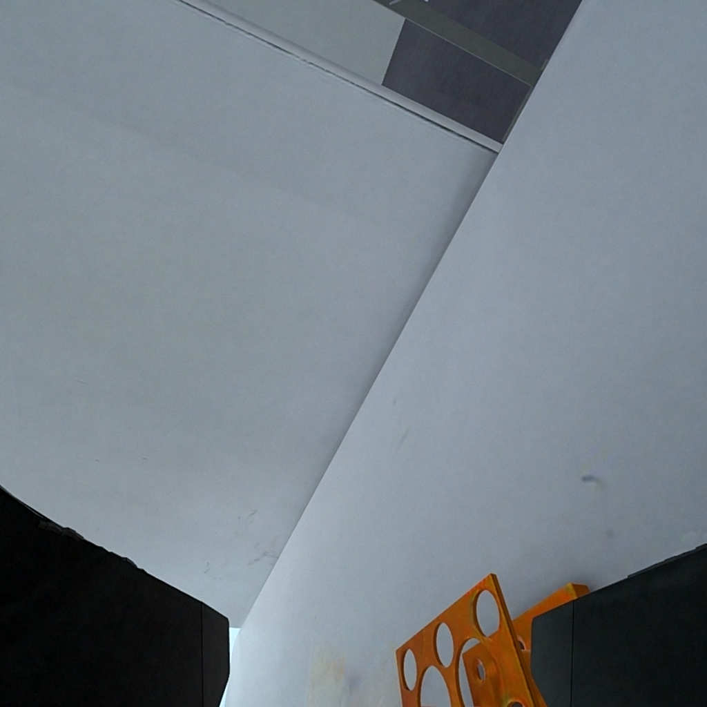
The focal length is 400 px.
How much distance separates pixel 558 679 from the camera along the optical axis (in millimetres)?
68

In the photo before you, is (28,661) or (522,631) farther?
(522,631)

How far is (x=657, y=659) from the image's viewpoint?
0.048 metres

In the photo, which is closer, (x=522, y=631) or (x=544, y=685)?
(x=544, y=685)

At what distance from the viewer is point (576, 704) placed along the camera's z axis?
0.207 feet

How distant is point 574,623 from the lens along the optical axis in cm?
6.4

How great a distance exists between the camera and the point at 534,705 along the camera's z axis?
0.141 meters

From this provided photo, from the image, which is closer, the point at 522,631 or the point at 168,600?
the point at 168,600

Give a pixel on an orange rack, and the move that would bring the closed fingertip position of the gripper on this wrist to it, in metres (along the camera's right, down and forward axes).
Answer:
[500,672], offset (0.053, 0.076, 0.079)

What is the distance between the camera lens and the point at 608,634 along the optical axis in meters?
0.056

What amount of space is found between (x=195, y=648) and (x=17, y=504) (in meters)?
0.045

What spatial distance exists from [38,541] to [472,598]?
0.640 feet

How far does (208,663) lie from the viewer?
0.067 metres

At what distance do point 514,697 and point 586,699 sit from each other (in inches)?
4.67

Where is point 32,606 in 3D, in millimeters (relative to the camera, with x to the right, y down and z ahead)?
(-26, 21, 32)

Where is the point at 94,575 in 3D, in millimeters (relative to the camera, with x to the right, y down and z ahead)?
(-26, 22, 40)

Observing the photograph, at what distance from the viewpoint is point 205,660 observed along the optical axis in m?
0.065

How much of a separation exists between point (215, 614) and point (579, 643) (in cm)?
6.0
